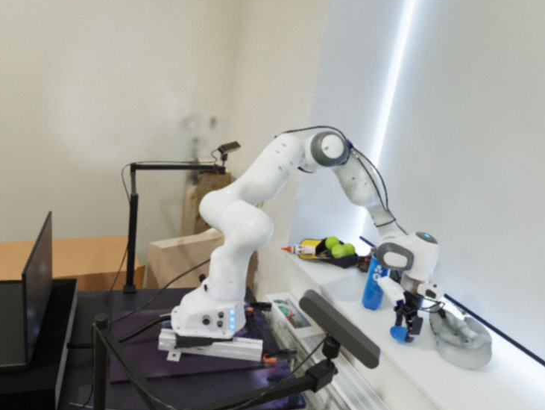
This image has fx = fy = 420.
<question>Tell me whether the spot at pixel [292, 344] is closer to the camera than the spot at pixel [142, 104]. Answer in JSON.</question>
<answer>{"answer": true}</answer>
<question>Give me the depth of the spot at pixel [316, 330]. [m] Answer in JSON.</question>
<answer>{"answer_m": 1.68}</answer>
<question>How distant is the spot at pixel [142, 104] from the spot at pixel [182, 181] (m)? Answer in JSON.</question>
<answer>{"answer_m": 0.51}</answer>
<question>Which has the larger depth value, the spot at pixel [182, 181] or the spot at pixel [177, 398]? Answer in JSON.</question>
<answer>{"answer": "spot at pixel [182, 181]"}</answer>
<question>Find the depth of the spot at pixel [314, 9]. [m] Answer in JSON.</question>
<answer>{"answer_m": 1.70}</answer>
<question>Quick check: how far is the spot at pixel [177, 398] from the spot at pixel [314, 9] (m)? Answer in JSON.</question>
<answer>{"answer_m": 1.48}</answer>
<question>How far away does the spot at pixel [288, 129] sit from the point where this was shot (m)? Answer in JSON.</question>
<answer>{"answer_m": 1.91}</answer>
